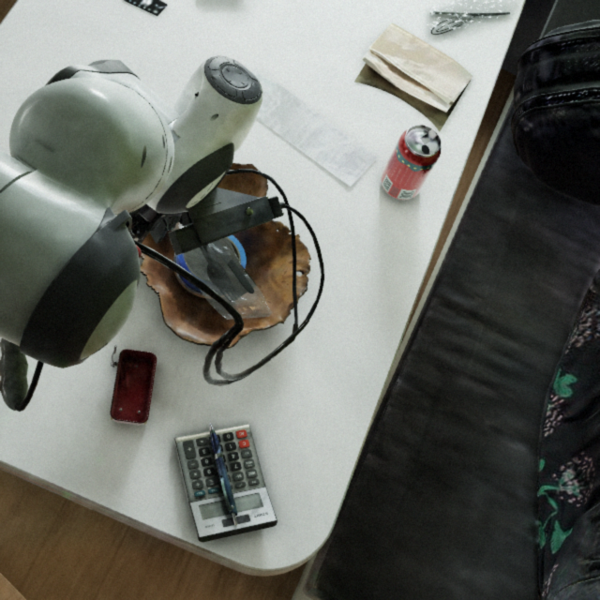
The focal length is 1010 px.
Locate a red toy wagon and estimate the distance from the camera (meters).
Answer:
[133, 397], 1.322 meters

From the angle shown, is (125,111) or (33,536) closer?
(125,111)

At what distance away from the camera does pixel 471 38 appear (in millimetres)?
1755

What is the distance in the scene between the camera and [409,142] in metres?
1.480

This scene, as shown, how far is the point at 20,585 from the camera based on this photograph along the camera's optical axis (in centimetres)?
189.8

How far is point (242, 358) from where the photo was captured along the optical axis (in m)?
1.405

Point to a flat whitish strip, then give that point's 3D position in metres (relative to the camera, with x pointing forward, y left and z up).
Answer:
(302, 135), at (1.590, -0.004, 0.260)

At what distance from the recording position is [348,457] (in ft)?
4.501

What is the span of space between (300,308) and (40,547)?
0.832 meters

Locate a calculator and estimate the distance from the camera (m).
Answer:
(205,470), 1.307 m

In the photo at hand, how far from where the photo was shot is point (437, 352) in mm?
1712

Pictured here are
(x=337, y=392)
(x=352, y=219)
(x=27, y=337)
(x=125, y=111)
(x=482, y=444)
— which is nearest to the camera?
(x=27, y=337)

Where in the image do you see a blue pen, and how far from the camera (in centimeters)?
(227,494), 128.2 centimeters

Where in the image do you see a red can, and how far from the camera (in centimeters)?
(410, 177), 151.2 centimeters

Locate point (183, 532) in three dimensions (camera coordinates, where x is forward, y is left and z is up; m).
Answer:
(1.284, 0.149, -0.296)

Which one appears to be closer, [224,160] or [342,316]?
[224,160]

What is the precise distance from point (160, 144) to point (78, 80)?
0.087 m

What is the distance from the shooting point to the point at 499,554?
1576mm

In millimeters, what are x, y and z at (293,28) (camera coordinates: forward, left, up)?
(1685, 10, 454)

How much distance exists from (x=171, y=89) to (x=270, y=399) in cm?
53.2

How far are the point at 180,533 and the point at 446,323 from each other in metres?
0.663

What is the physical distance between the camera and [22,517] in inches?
76.96
